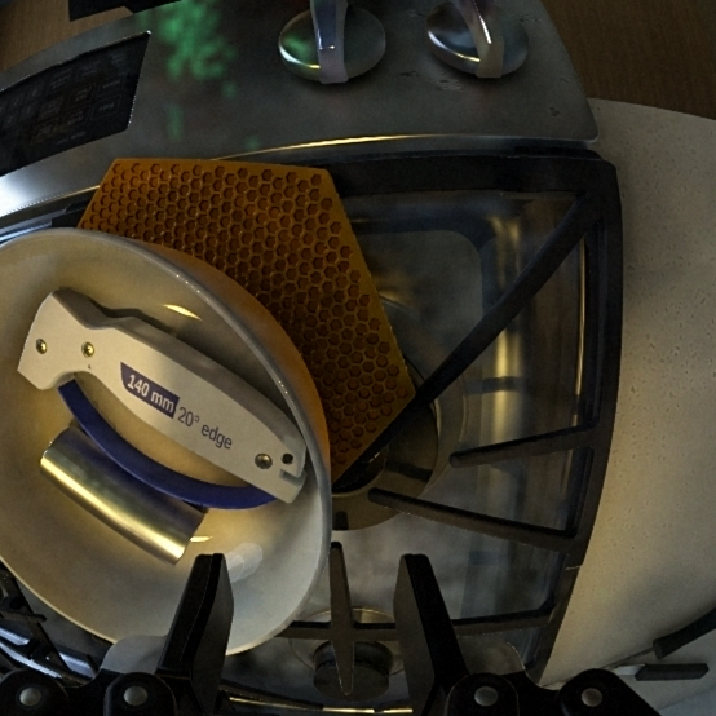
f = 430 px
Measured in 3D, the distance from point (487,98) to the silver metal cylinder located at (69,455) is 0.250 meters.
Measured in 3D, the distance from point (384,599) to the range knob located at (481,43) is 0.371 meters.
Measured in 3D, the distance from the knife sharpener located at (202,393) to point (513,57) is 0.199 meters.
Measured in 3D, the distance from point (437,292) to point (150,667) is 0.230 meters.
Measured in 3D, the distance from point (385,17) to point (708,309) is 0.255 meters.
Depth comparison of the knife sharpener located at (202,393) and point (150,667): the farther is the knife sharpener located at (202,393).
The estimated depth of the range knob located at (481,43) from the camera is 0.148 meters.
